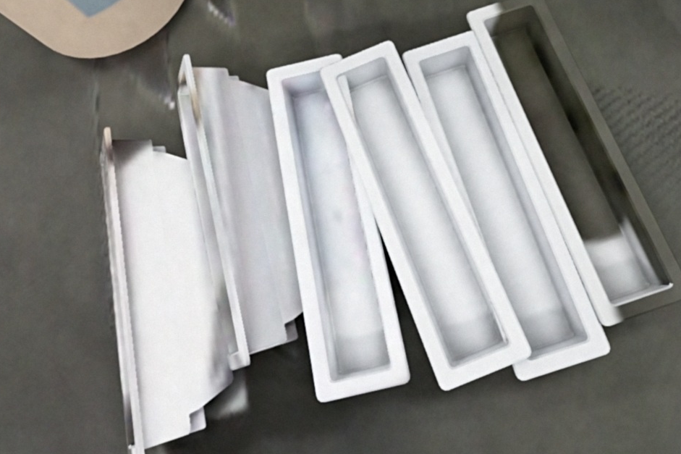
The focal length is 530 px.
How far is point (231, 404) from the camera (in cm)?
22.7
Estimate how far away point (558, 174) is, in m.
0.22
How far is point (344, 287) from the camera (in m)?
0.22
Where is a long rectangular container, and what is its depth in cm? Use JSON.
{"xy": [510, 45], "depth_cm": 24.1}
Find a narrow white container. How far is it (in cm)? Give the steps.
Location: (147, 270)
Opposite edges: (154, 146), (182, 435)
Size in the image = sqrt((182 - 154)^2 + (435 - 146)^2) = 290 px
Actual size ≈ 12.3 cm
Distance from the camera = focal length * actual size / size in the image = 530 * 12.3 / 290 = 22.5 cm
